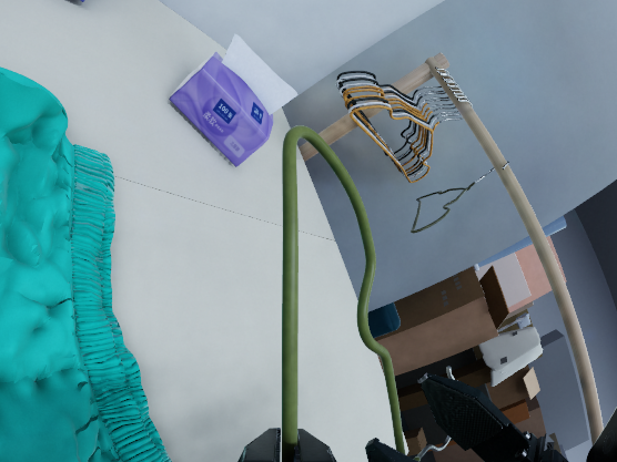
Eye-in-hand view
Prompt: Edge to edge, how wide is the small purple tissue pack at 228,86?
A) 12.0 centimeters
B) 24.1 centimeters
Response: A)

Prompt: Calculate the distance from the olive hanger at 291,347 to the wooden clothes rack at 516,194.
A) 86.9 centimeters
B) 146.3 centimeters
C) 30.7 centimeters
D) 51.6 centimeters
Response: D)

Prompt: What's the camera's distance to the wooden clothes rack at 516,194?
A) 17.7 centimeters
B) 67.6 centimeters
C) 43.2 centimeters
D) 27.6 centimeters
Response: C)

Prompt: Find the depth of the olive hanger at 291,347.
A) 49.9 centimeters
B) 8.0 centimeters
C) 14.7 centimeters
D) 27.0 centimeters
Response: B)

